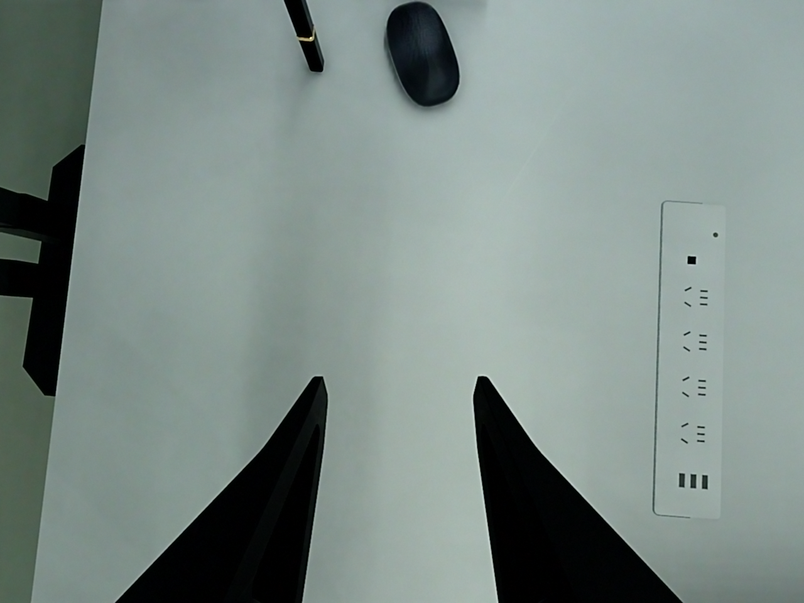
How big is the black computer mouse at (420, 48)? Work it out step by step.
Real span: about 9.8 cm
Endpoints: (405, 3), (440, 104)
Span in pixels = sqrt((440 - 405)^2 + (104 - 3)^2) = 107 px
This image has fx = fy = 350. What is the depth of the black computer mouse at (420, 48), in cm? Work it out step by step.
Distance from the camera = focal length * real span / span in pixels = 350 * 9.8 / 107 = 32.1 cm
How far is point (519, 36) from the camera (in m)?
0.355
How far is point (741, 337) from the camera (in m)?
0.335
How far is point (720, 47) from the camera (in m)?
0.353
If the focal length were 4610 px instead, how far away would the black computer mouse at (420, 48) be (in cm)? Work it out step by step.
Distance from the camera = focal length * real span / span in pixels = 4610 * 9.8 / 107 = 422.2 cm
